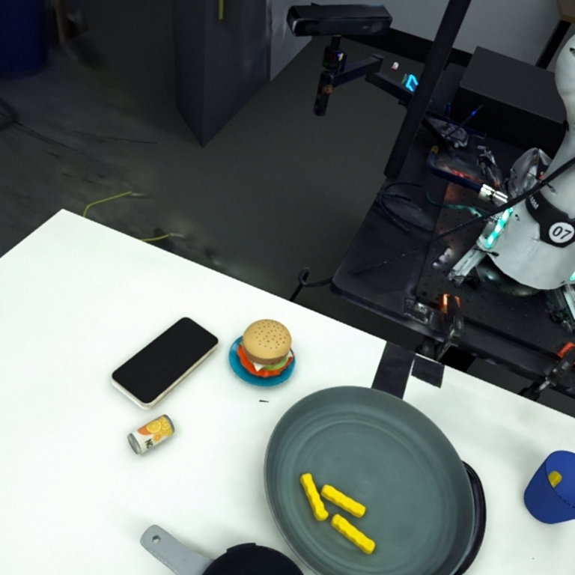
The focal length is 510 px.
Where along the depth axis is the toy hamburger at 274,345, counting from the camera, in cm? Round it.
70
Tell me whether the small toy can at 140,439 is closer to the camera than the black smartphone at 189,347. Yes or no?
yes
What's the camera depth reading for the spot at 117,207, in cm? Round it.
206
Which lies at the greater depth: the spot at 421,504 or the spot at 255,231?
spot at 255,231
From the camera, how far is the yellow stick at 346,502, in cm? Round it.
58
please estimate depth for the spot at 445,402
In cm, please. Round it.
77
